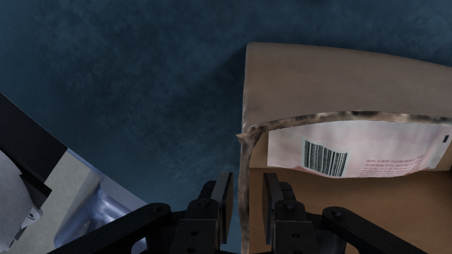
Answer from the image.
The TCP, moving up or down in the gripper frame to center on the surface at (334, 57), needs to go 72mm up.
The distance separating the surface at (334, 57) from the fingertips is 107mm.
